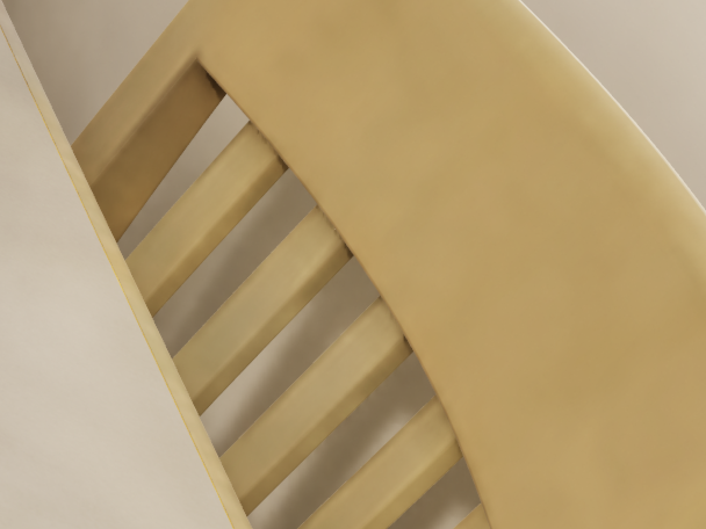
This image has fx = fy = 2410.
Measured from the camera, the farther of the spot at x=474, y=275 and the spot at x=583, y=477 is the spot at x=474, y=275.
Measured from the camera, the farther of the spot at x=520, y=240 and the spot at x=271, y=35 is the spot at x=271, y=35.
Looking through the camera, the chair at pixel x=468, y=175 is about 82.0 centimetres away.
The distance between the lens and the spot at x=636, y=238 is 73.3 centimetres.
The distance from the spot at x=520, y=127 to the spot at x=583, y=477 is 16.8 centimetres.
The distance of the chair at pixel x=468, y=175 from the spot at x=520, y=240 is about 4.8 centimetres.
The picture puts the spot at x=613, y=324 at a depth of 71.7 centimetres.
